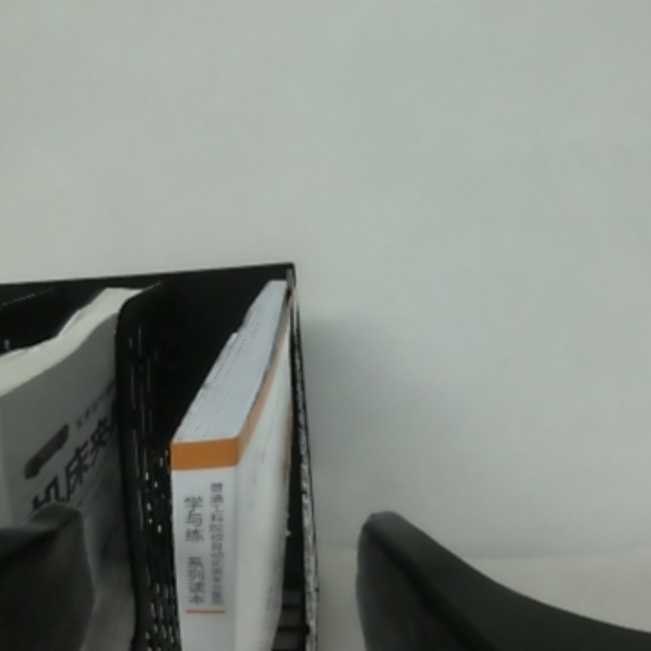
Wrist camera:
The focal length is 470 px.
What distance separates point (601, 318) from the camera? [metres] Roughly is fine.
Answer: Around 0.29 m
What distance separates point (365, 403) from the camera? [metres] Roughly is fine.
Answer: Around 0.36 m
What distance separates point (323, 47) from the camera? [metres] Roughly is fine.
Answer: Around 0.29 m
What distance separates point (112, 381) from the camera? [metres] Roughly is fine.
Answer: Around 0.21 m
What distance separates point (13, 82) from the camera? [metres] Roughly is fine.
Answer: Around 0.39 m
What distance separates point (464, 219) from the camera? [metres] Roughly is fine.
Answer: Around 0.30 m
